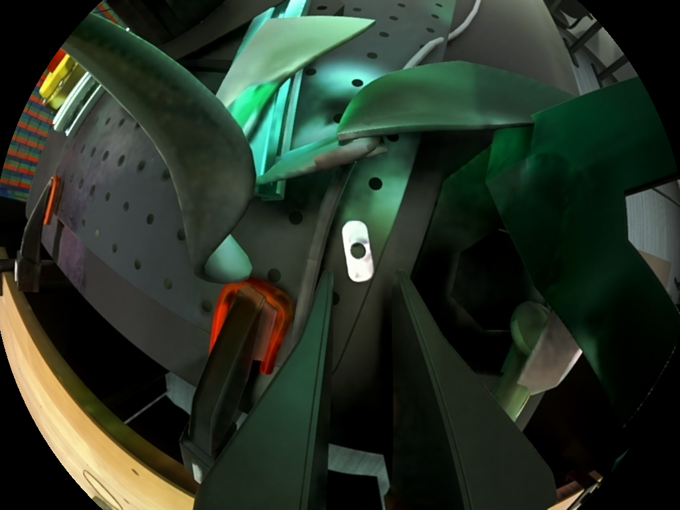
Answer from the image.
depth of the oblong plate at pixel [360, 274] ... 0.091 metres
depth of point [424, 88] ... 0.080 metres
depth of point [429, 309] ... 0.102 metres
depth of point [119, 218] ... 0.096 metres
depth of point [582, 147] ... 0.036 metres
depth of point [377, 2] ... 0.101 metres
lens-to-point [272, 245] distance ... 0.095 metres
